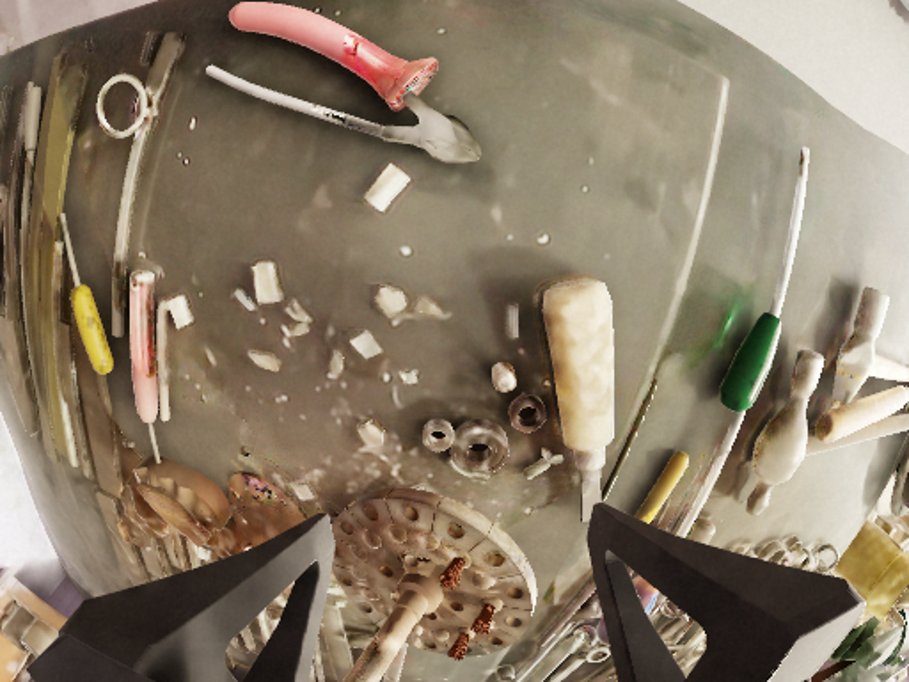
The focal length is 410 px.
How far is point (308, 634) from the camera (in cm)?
8.0
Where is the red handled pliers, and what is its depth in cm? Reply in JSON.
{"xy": [430, 132], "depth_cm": 15.6}
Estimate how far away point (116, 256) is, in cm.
17.7
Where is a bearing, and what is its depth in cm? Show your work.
Position in the image: (466, 436)
Edge pixels: (450, 446), (507, 446)
Size in the image = 507 - 450 = 57 px
Physical size ≈ 2.9 cm
Depth = focal length * physical size / size in the image = 410 * 2.9 / 57 = 20.9 cm
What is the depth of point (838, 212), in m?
0.173
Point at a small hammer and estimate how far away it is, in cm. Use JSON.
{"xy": [883, 407], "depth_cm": 18.2}
